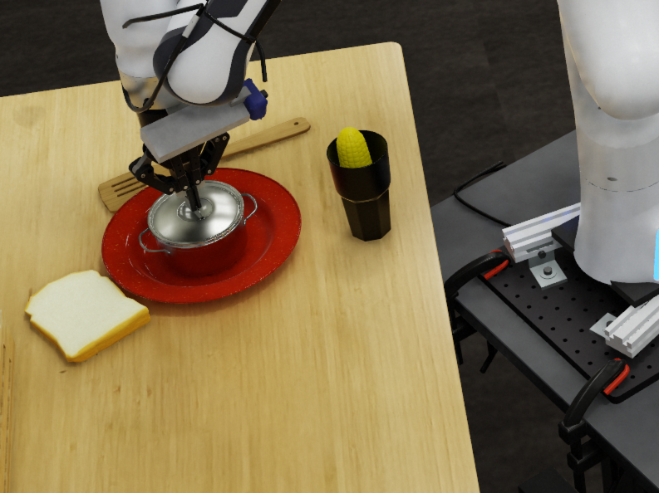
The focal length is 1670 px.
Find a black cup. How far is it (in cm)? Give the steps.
Position in the image: (369, 202)
Endpoints: (337, 193), (390, 179)
Apparent size = √((390 − 337)² + (193 − 179)²) = 55 px
Physical size ≈ 6.7 cm
Distance from the camera = focal length × physical size / apparent size = 1670 × 6.7 / 55 = 203.4 cm
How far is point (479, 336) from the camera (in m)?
3.143
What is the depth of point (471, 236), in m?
2.247
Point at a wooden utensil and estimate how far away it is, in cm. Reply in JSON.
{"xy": [296, 124], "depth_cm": 230.7}
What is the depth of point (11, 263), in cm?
216.0
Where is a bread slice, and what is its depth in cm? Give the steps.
Position in the image: (90, 324)
Endpoints: (44, 336), (120, 289)
Apparent size = √((120 − 44)² + (336 − 289)²) = 89 px
Physical size ≈ 10.7 cm
Distance from the camera = focal length × physical size / apparent size = 1670 × 10.7 / 89 = 200.8 cm
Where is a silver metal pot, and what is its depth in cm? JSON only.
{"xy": [222, 256], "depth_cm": 208.1}
